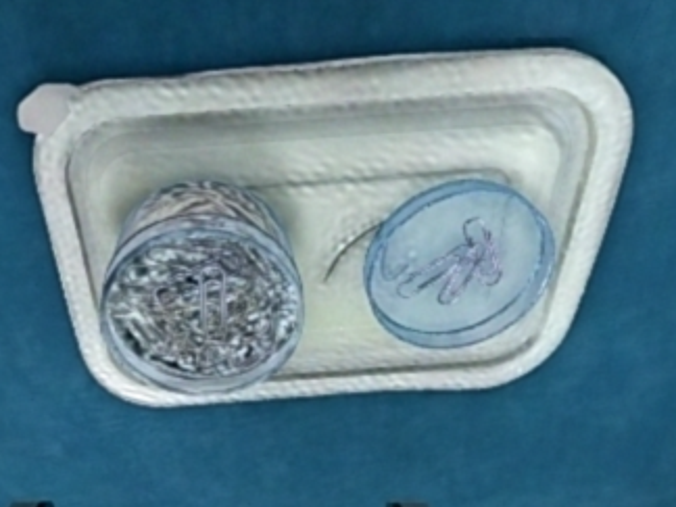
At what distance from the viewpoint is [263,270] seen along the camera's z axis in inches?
7.25

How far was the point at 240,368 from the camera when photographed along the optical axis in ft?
0.649

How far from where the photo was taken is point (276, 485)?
0.279 meters

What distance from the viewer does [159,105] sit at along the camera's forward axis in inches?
7.23

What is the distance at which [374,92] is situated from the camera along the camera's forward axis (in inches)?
7.63

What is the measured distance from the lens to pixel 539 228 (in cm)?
22.3

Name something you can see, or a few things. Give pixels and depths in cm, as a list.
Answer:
- clear round lid [422,224]: 21.6 cm
- round container [230,201]: 18.4 cm

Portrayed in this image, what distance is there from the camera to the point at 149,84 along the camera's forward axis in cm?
18.0
